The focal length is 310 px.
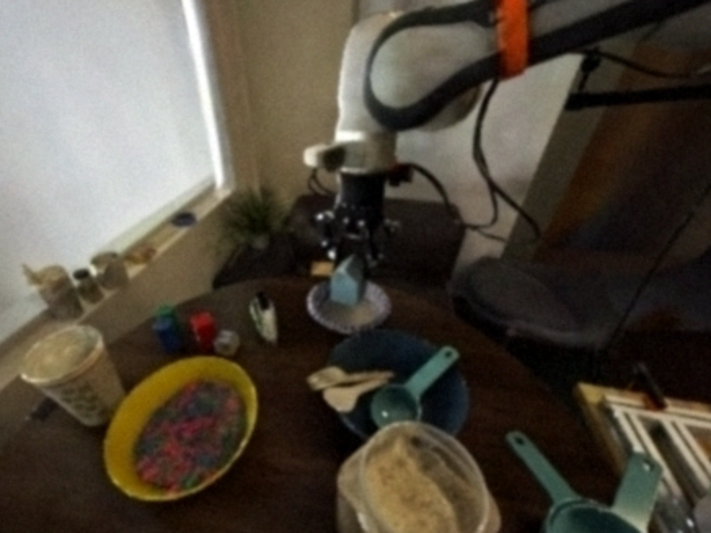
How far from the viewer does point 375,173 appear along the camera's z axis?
1.519ft

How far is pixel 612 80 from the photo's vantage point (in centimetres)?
156.1

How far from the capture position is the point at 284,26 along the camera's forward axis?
4.865ft

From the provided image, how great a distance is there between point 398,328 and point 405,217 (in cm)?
123.1

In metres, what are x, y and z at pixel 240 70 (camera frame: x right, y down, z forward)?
(-0.650, -1.015, 1.544)

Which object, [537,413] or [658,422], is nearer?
[537,413]

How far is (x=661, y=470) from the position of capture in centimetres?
35.1

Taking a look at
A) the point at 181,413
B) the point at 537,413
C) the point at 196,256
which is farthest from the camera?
the point at 196,256

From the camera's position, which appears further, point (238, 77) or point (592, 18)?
point (238, 77)

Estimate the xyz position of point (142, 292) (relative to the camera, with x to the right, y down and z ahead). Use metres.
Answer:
(-0.795, 0.094, 0.966)

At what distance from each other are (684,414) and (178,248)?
148.8cm

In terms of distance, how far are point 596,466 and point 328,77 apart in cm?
173.3

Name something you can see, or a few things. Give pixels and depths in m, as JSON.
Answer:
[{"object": "large teal measuring cup", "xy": [556, 486], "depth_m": 0.338}, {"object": "chair", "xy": [589, 299], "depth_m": 1.778}, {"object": "yellow bowl", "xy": [155, 390], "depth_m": 0.364}, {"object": "small carton", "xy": [353, 292], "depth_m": 0.526}]

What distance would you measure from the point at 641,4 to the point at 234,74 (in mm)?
1674

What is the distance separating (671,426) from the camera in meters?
0.719

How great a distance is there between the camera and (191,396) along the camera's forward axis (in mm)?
379

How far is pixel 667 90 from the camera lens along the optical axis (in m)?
0.789

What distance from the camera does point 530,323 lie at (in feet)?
5.238
